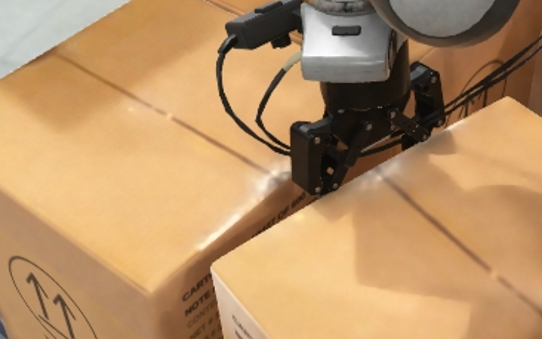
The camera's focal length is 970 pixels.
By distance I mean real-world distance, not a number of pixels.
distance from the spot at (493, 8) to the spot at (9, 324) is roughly 718 millimeters
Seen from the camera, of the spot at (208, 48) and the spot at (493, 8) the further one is the spot at (208, 48).
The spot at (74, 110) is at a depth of 944 millimeters.
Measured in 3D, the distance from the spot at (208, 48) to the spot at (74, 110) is 156 millimeters.
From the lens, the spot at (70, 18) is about 1620 millimeters away.
